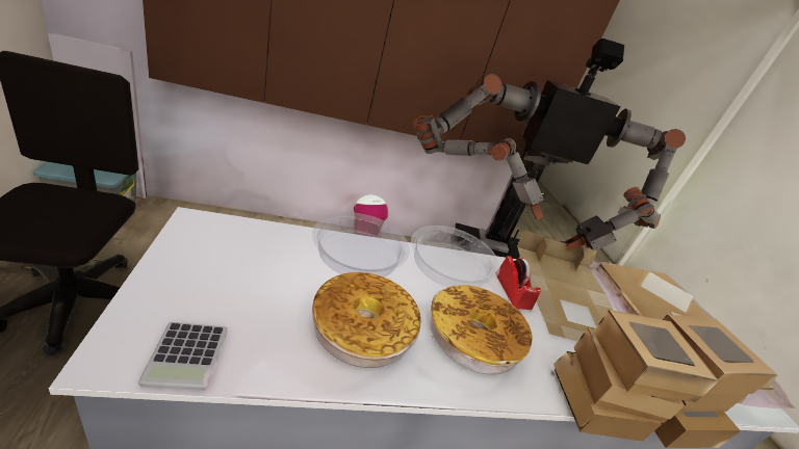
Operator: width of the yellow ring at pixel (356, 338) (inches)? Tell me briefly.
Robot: Around 10.3 inches, I'd say.
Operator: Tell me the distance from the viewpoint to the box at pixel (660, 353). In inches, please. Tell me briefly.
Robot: Looks like 32.2 inches.
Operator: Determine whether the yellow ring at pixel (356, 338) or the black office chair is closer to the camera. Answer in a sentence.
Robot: That's the yellow ring.
